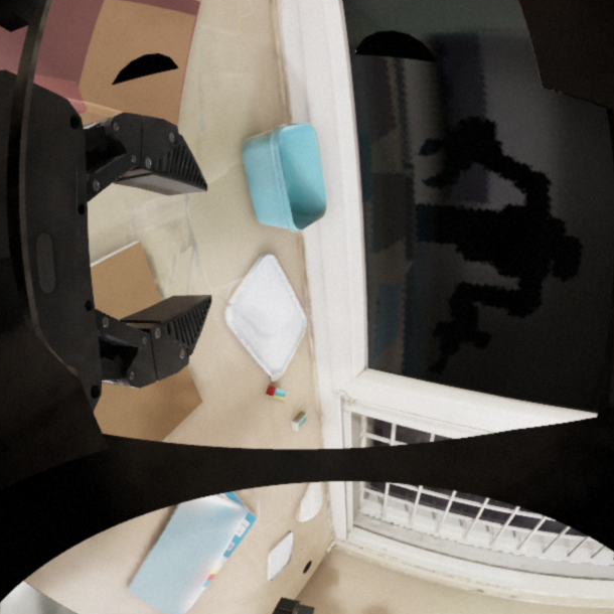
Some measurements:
In this image, is the small white tray at (280, 556) over 100 centimetres away from the camera? Answer yes or no. Answer: no
In this image, is the empty light blue tub at (280, 199) over 70 centimetres away from the camera? Answer yes or no. Answer: no
In this image, is the white rectangular lid at (257, 311) over 20 centimetres away from the camera? Answer yes or no. Answer: yes
In this image, is the light blue book at (198, 540) over 20 centimetres away from the camera? Answer yes or no. Answer: yes
In this image, is the point at (423, 18) over 70 centimetres away from the camera? Answer yes or no. Answer: no
In this image, is the point at (111, 351) over 30 centimetres away from the camera? Answer yes or no. Answer: no
What's the z-distance of the point at (564, 405) from the camera? Answer in cm. Round it. Answer: 42
The point at (552, 303) vs the point at (248, 568): is the first one farther from the camera? Answer yes or no. Answer: no
